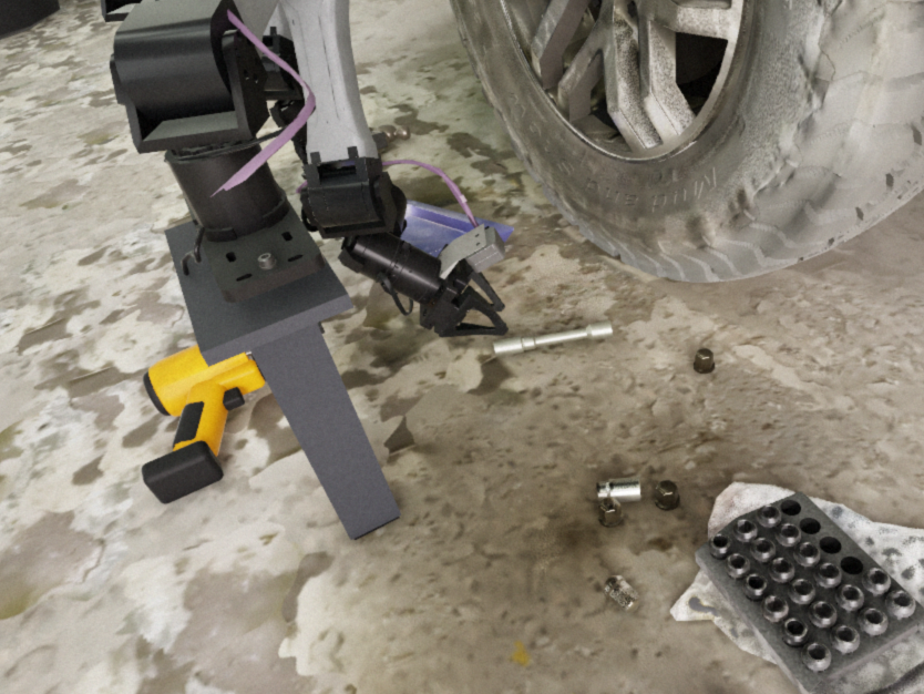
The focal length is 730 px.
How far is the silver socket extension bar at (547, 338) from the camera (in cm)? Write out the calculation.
Actual size ≈ 15.1 cm
Endpoints: (494, 348), (611, 328)
Apparent size = sqrt((611 - 494)^2 + (348 - 328)^2) = 119 px
Distance from the camera = focal length * actual size / apparent size = 730 * 15.1 / 119 = 92.6 cm
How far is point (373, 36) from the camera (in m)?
2.138
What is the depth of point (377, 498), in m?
0.730
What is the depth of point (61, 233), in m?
1.417
